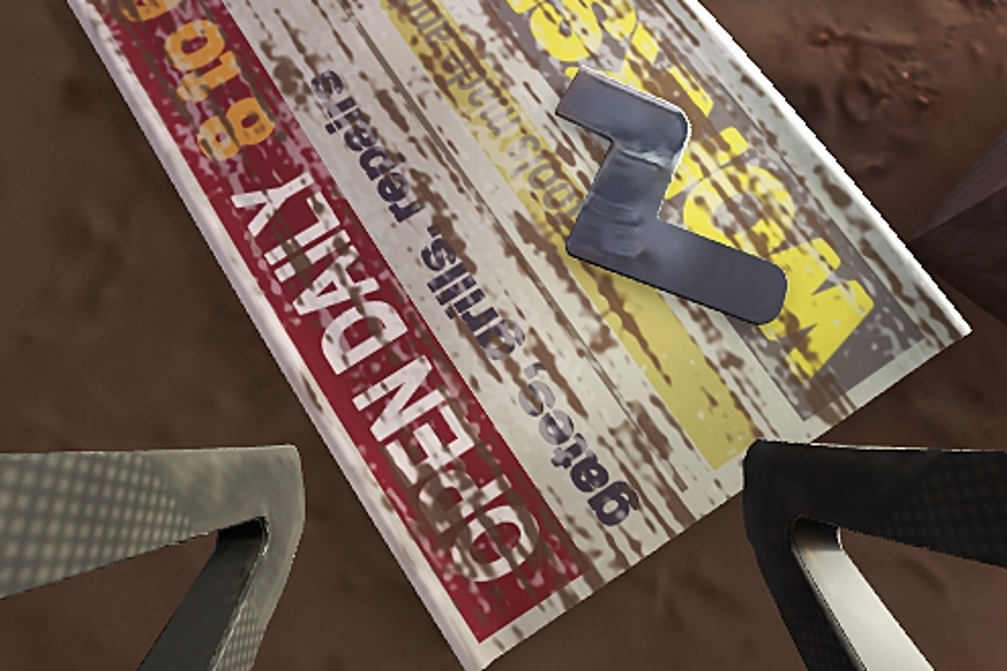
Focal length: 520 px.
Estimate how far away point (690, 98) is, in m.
0.285
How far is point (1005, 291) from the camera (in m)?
0.251
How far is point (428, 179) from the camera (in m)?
0.278
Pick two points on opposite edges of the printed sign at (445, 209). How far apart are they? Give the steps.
Real size ~ 30.2 cm
Edge pixels: (262, 336), (717, 22)
Size in pixels = sqrt((717 - 262)**2 + (336 - 22)**2) = 553 px
